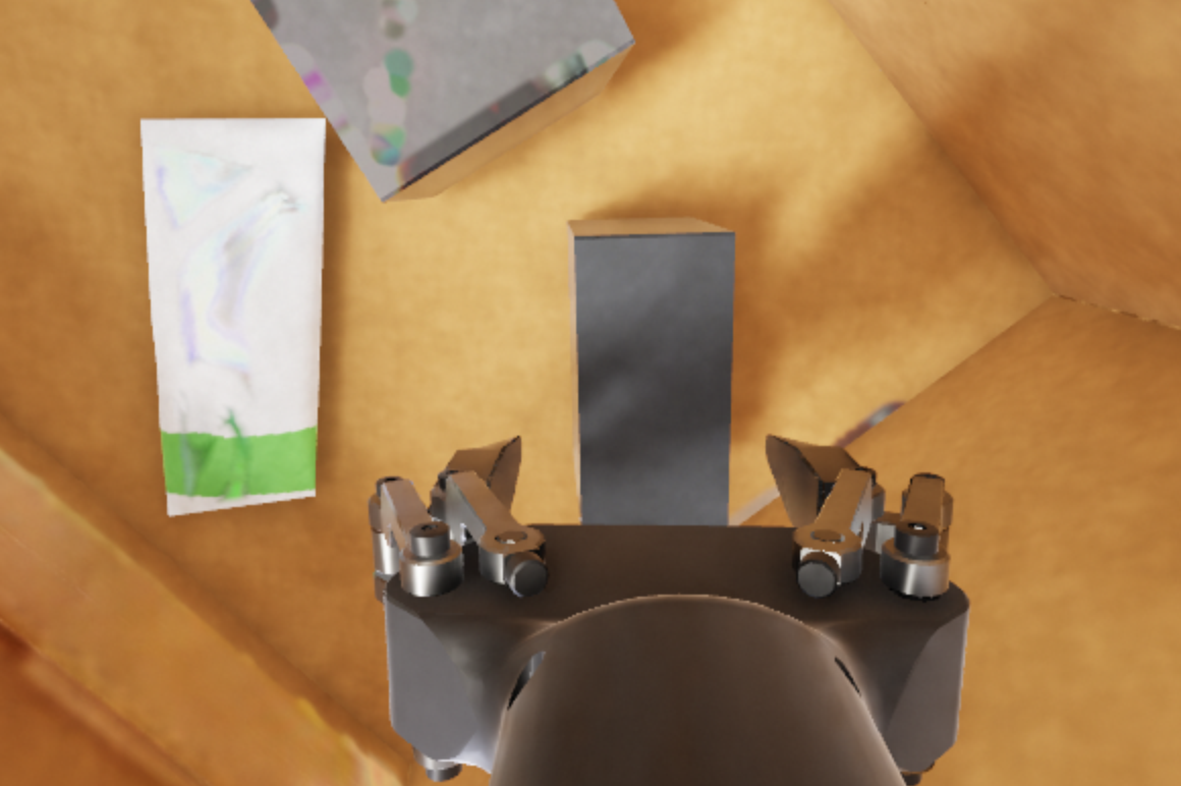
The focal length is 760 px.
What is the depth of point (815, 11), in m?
0.270
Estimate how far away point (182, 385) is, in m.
0.263
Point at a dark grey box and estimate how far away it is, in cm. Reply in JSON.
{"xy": [444, 51], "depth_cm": 17.3}
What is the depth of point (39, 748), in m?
0.217
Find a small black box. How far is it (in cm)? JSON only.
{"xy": [650, 424], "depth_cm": 23.0}
